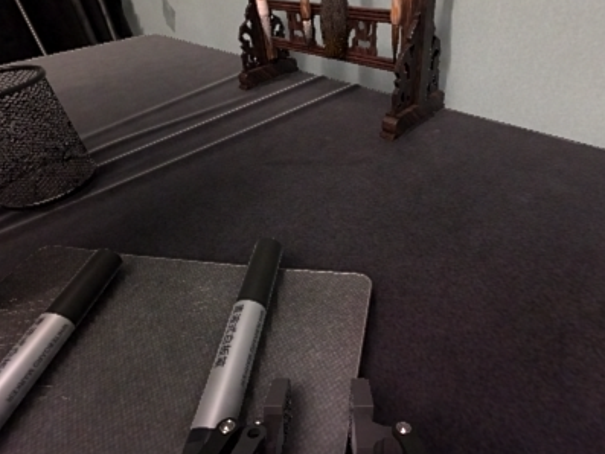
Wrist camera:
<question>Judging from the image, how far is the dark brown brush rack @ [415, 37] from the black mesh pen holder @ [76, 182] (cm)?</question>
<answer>33.5 cm</answer>
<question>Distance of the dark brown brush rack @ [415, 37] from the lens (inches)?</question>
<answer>12.0 in</answer>
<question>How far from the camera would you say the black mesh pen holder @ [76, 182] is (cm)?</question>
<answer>33.6 cm</answer>
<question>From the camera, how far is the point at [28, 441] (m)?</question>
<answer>0.172 m</answer>
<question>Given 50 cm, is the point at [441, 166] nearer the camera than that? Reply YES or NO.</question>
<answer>YES</answer>
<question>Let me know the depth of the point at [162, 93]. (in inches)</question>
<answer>21.0 in</answer>
